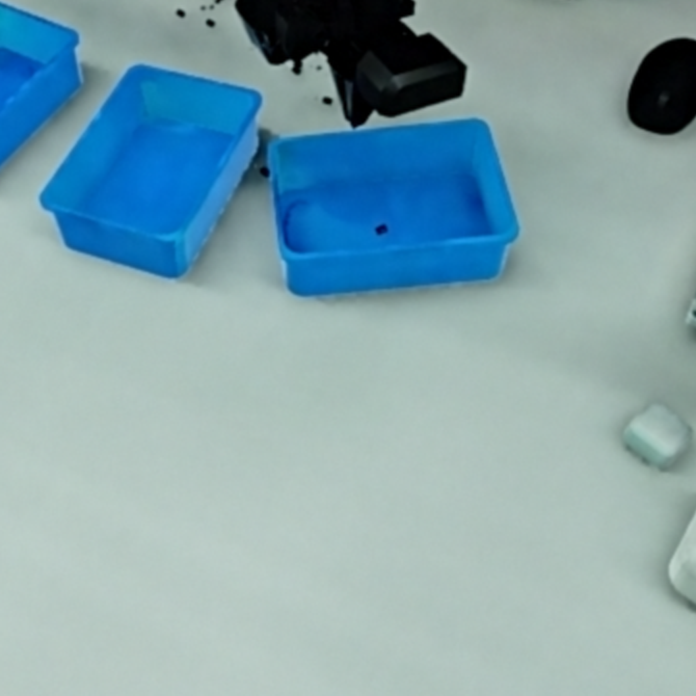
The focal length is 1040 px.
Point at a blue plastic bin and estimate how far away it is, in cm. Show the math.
Location: (124, 214)
Edge pixels: (99, 258), (201, 77)
Span in pixels = √((201 - 99)² + (258 - 77)²) = 208 px
True span ≈ 17.7 cm
Distance = focal length · true span / span in pixels = 1040 · 17.7 / 208 = 88.5 cm
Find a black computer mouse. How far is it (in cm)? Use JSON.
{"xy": [675, 101], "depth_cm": 82.8}
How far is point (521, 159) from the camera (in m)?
0.840
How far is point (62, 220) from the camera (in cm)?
79.6
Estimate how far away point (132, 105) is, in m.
0.886
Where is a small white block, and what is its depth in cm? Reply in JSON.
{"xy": [666, 432], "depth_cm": 65.2}
